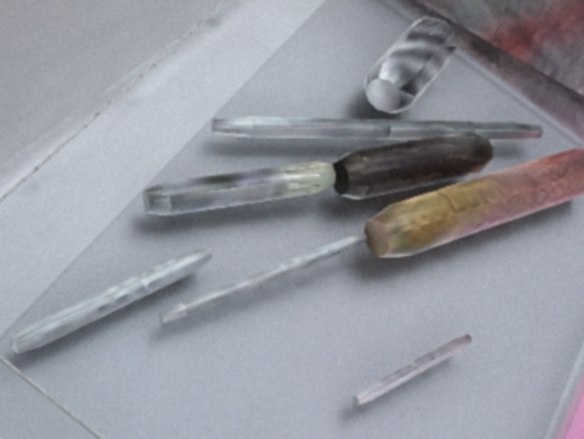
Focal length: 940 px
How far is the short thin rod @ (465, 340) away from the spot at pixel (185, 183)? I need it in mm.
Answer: 67 millimetres.
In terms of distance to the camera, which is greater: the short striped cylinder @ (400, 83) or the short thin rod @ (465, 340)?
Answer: The short striped cylinder.
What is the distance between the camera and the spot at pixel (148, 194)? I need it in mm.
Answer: 193 millimetres.
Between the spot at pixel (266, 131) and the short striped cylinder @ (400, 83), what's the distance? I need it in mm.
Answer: 37 millimetres.
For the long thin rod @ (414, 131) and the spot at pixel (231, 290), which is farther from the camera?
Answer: The long thin rod @ (414, 131).
